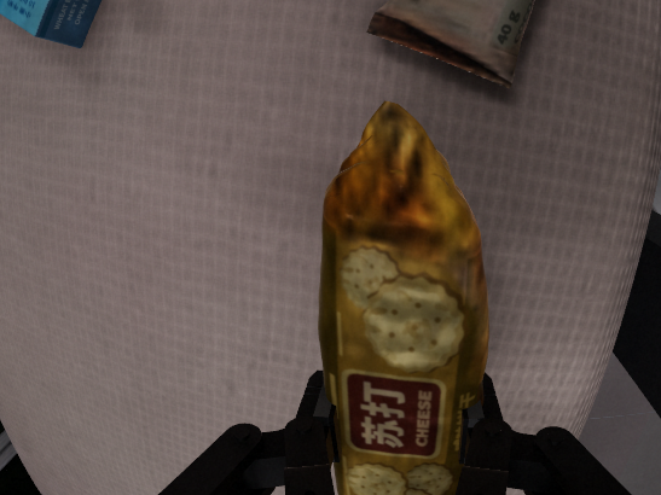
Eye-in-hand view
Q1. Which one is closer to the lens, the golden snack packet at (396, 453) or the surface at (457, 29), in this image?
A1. the golden snack packet at (396, 453)

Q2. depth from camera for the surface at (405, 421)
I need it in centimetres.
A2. 13 centimetres

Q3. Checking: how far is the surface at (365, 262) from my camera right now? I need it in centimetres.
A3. 12 centimetres

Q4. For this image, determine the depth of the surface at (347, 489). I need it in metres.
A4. 0.15 metres

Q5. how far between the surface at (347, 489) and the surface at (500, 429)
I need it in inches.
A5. 3 inches

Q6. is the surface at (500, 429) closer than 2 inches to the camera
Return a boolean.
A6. false

